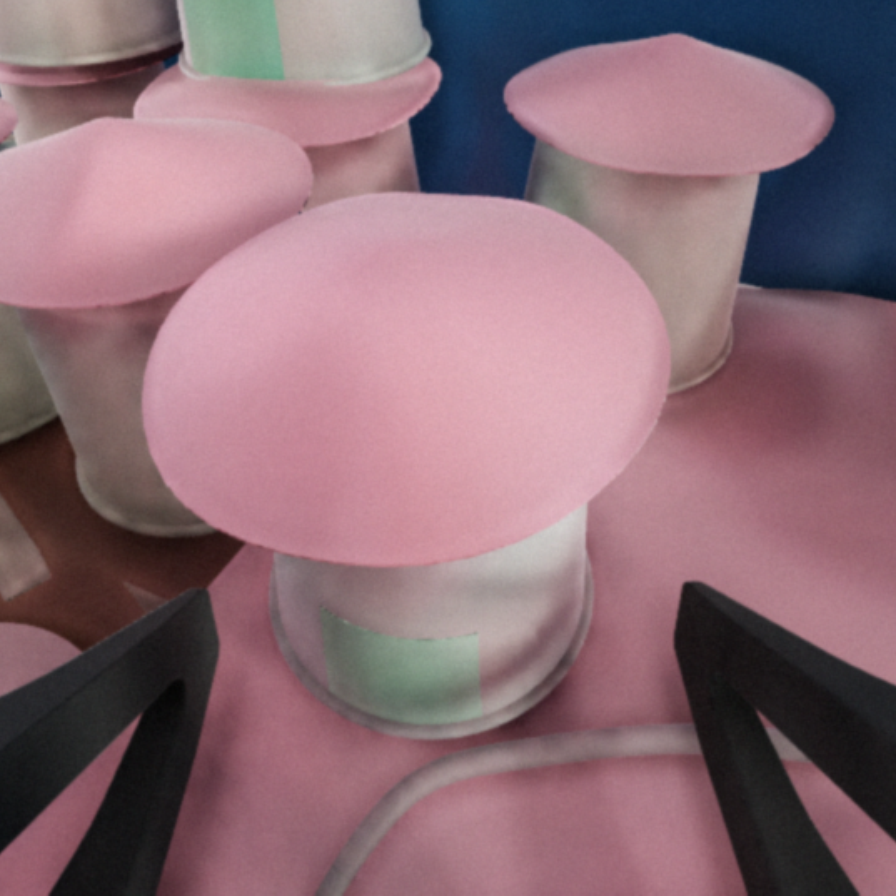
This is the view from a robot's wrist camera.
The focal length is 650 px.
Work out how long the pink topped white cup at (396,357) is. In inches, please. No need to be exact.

4

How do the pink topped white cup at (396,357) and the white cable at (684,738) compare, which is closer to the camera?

pink topped white cup

